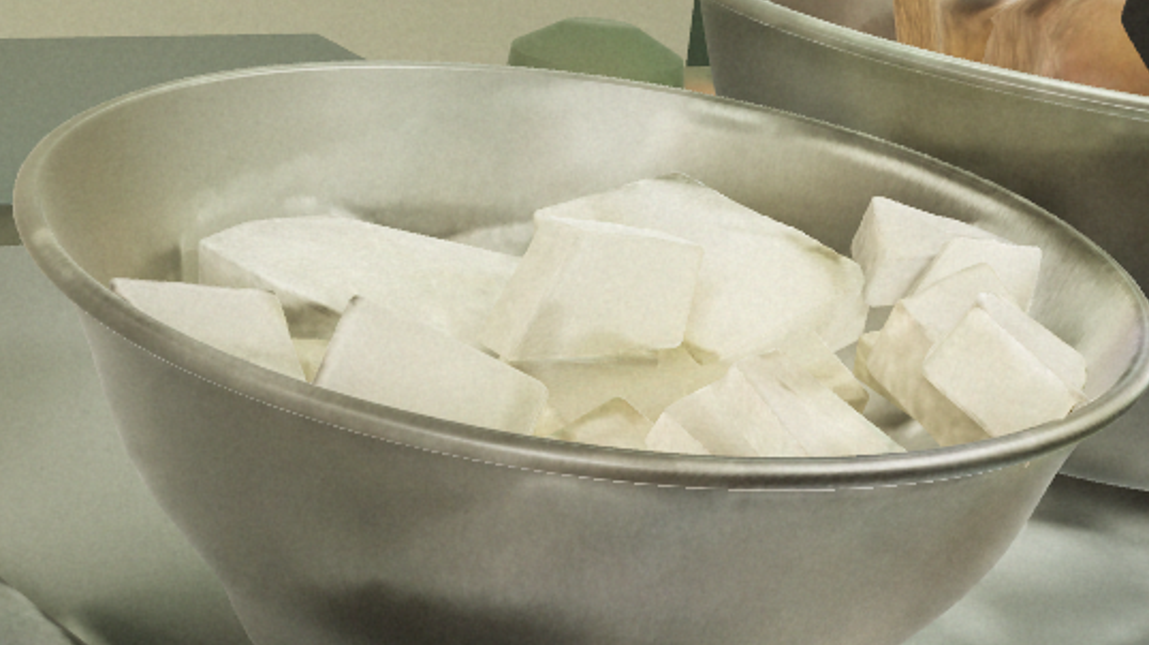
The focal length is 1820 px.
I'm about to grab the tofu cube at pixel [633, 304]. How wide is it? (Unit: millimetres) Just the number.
30
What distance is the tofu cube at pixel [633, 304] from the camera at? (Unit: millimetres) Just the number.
290
